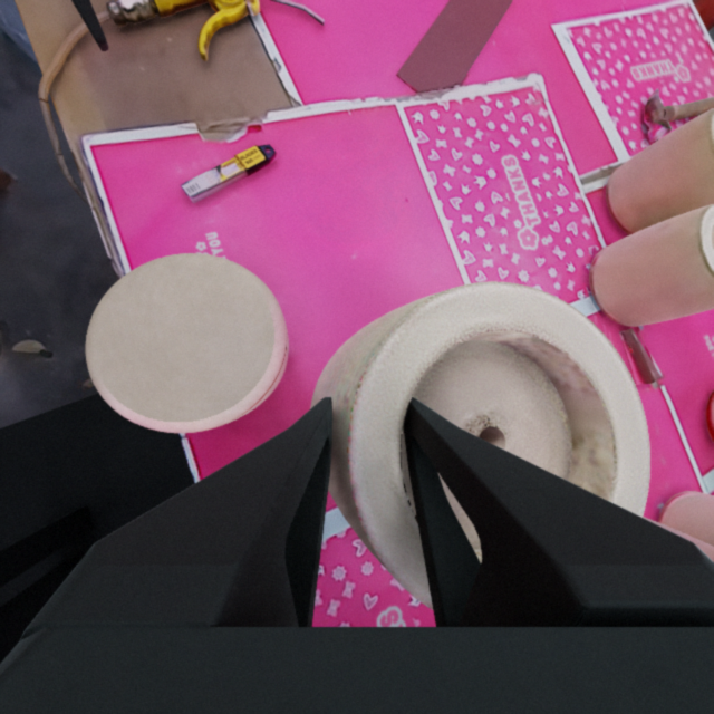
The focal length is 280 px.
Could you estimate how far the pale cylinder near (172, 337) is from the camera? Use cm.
~20.5cm.
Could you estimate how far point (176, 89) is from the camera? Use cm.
~36.0cm.
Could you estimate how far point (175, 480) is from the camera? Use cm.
~66.6cm.
